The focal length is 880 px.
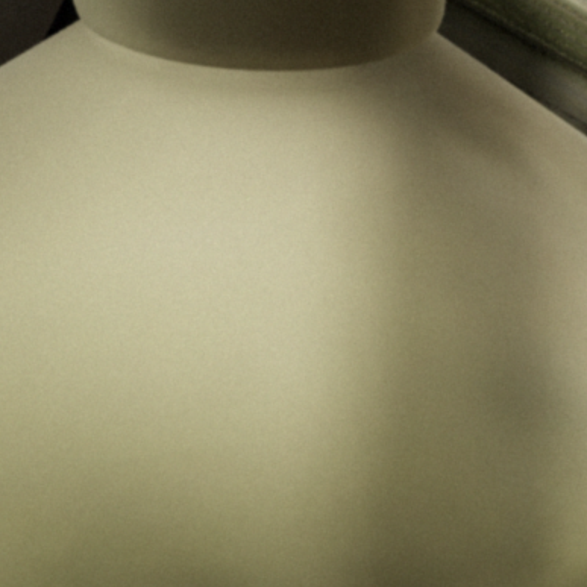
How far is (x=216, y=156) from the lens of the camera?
5.5cm

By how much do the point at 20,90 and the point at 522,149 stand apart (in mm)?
36

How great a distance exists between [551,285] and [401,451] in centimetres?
1.6

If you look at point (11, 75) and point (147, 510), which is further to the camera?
point (11, 75)

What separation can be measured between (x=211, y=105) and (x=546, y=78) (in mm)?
135

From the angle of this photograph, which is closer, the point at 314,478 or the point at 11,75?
the point at 314,478

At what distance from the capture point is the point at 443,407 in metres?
0.050

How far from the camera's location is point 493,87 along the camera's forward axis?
69mm

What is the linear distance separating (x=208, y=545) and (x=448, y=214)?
0.026m

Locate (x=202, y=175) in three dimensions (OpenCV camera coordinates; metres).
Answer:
(-0.006, -0.007, 0.055)

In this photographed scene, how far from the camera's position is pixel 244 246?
0.053 m

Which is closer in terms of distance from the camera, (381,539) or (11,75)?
(381,539)

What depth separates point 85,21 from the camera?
6.2 cm

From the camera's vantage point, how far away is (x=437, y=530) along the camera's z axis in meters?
0.047

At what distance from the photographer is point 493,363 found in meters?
0.052

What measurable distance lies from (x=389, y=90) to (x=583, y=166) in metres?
0.019

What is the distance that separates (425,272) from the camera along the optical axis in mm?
54

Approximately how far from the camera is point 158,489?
0.153ft

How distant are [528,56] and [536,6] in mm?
12

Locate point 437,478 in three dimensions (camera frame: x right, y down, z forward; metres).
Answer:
(0.008, 0.010, 0.048)

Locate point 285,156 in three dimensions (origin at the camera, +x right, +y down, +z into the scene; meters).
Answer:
(0.000, -0.009, 0.056)
